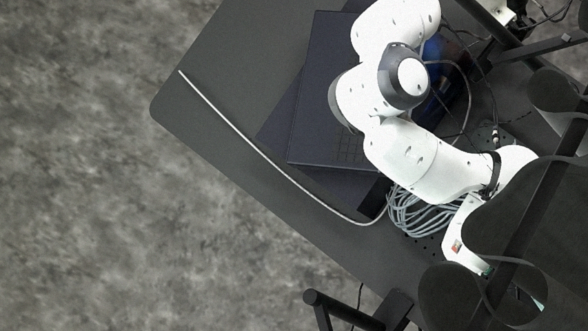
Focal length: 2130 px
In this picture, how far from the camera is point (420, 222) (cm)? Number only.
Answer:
441
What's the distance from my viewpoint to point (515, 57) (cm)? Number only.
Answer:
398
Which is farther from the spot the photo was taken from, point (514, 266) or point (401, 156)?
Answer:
point (401, 156)
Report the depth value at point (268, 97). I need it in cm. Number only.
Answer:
465
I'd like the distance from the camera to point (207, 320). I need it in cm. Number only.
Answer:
571
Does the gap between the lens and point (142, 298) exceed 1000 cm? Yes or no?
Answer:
No.
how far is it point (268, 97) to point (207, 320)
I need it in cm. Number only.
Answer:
121
